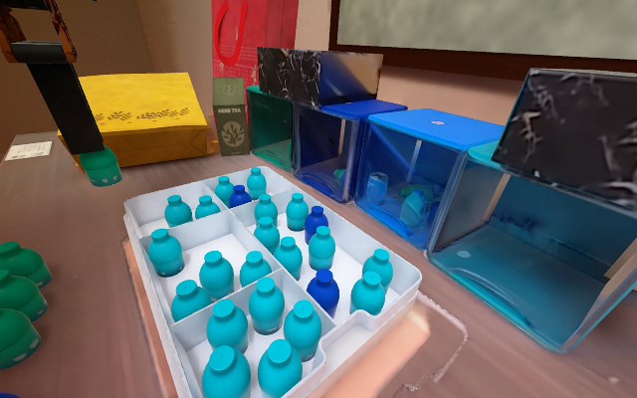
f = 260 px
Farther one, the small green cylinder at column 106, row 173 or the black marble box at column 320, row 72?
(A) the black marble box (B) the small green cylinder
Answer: A
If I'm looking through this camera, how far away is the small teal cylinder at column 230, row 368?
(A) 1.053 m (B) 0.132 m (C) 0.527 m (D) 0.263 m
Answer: B
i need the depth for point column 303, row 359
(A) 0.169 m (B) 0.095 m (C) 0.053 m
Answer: A
